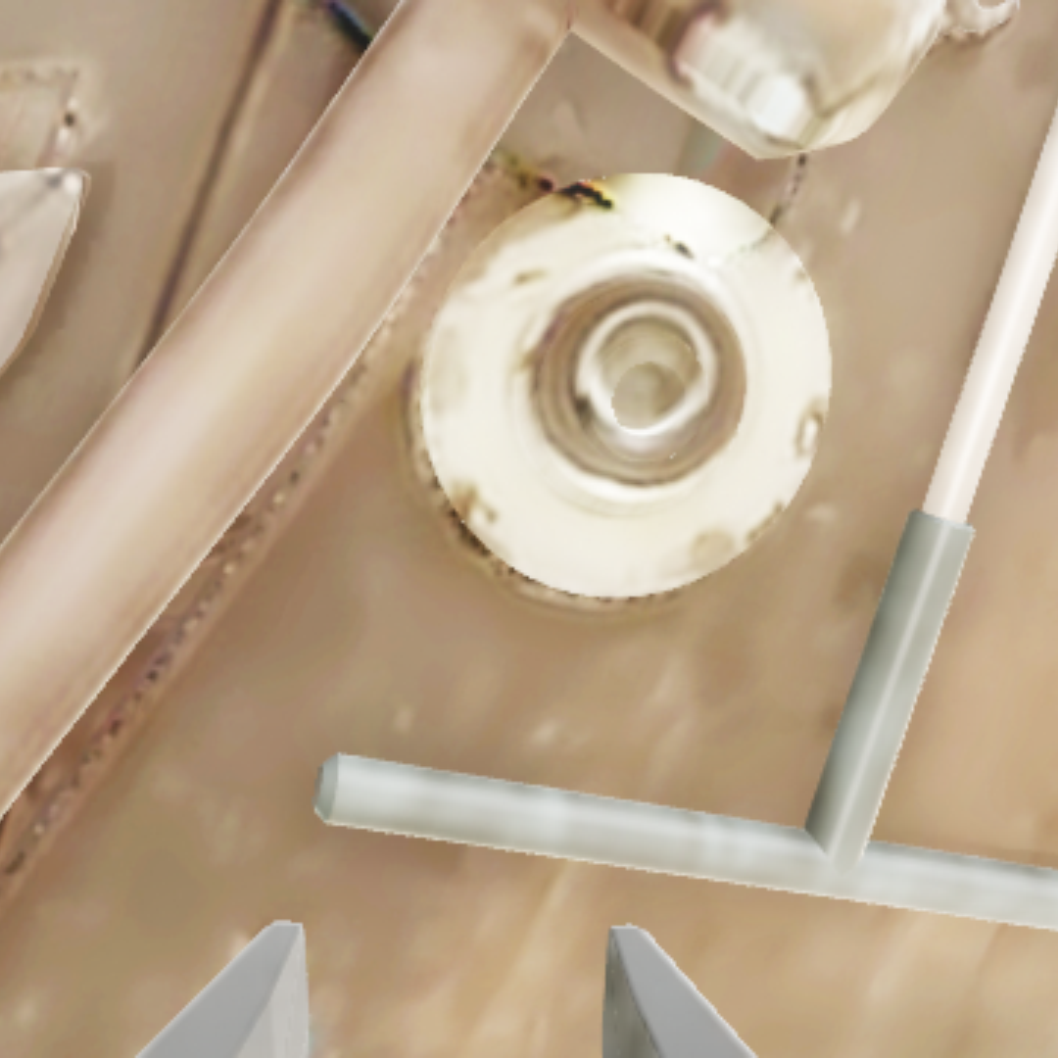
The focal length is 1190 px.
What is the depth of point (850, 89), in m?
0.145
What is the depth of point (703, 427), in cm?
17.6
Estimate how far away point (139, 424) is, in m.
0.151
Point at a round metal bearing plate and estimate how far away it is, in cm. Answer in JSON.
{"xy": [624, 354], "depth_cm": 16.9}
